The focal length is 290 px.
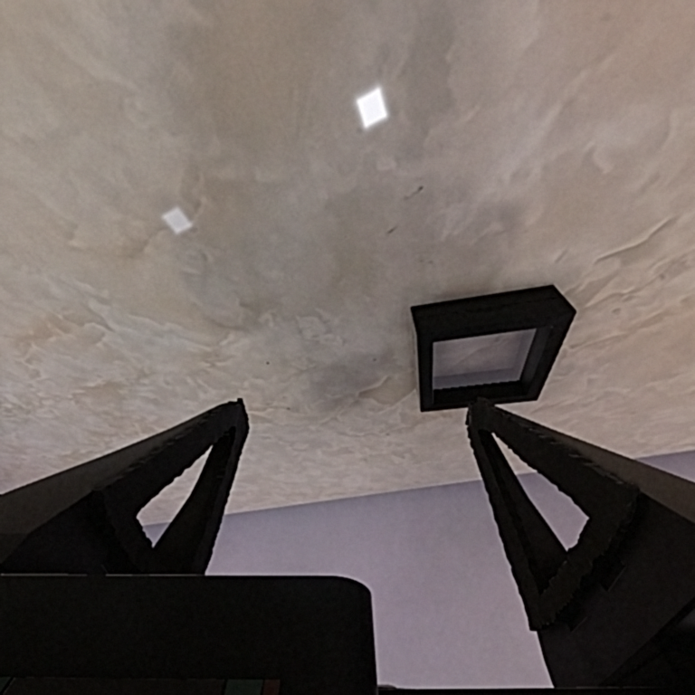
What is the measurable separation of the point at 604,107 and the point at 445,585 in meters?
0.391

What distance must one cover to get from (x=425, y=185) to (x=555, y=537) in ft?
0.420

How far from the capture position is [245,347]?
0.176 metres

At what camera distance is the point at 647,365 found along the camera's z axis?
18.4cm

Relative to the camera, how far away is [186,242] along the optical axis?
13.0cm

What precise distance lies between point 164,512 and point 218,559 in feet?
0.344

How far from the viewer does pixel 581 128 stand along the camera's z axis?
3.91 inches

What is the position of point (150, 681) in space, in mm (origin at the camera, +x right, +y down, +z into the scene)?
(-20, 34, 30)

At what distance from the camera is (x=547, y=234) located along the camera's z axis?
0.412ft

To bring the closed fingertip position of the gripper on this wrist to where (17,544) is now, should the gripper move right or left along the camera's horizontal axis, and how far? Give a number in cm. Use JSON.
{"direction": "left", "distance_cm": 5.2}

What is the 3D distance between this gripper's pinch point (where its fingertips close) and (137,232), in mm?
123

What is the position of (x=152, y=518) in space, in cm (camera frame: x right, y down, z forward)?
(-29.5, 25.9, 43.8)

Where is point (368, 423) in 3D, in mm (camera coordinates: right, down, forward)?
(17, 62, 237)

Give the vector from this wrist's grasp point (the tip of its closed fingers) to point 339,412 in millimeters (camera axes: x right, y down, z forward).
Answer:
(-10, 24, 105)

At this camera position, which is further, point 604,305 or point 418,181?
point 604,305

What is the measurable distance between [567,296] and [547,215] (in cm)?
5.0

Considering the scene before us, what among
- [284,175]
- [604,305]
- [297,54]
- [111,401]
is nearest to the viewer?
[297,54]

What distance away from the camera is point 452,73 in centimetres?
9.0

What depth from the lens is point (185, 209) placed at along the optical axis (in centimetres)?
12.0

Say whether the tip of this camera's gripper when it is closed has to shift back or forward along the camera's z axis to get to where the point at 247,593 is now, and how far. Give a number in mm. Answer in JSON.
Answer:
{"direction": "back", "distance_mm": 83}

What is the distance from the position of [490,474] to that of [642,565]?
50 millimetres

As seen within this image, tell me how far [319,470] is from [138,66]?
12.06 inches

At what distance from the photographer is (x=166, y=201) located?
0.385 feet

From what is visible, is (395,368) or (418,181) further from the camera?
(395,368)

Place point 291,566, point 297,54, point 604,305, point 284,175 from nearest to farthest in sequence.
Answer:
1. point 297,54
2. point 284,175
3. point 604,305
4. point 291,566

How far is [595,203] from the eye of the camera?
11.6cm

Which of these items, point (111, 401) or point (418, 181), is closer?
point (418, 181)
